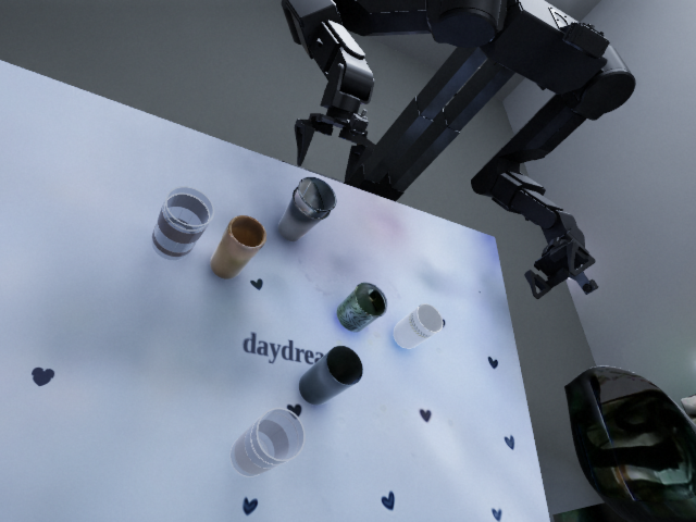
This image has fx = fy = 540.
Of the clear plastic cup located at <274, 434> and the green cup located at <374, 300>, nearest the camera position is the clear plastic cup.
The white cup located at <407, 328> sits 1073 mm from the camera.
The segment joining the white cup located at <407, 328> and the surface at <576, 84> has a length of 676 mm.
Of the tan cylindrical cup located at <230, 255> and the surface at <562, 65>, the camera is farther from the surface at <562, 65>.
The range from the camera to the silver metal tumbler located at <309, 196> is 1089 mm.
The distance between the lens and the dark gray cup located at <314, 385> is 900 mm.
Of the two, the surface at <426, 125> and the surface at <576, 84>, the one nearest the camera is the surface at <576, 84>.
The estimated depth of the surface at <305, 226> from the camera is 1063 mm.
